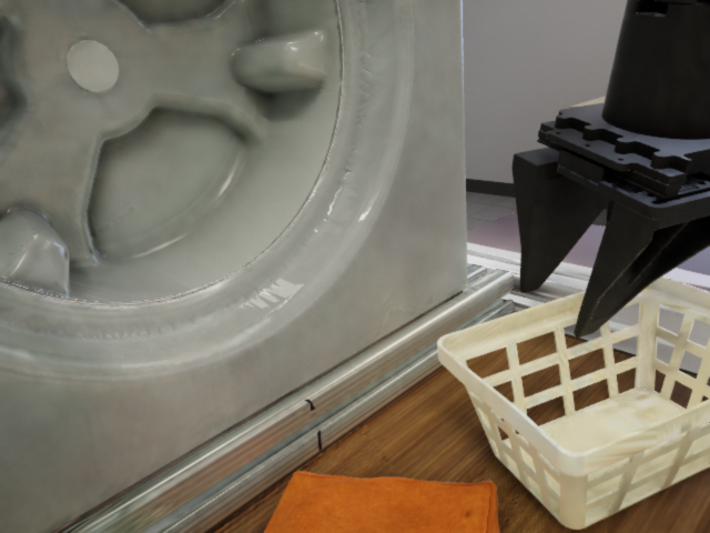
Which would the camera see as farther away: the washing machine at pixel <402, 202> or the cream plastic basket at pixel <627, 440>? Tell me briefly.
The washing machine is more distant.
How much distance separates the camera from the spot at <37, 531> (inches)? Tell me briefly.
Somewhere near 8.2 in.
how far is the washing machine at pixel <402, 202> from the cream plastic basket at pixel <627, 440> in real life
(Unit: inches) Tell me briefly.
Somewhere around 6.8 in.
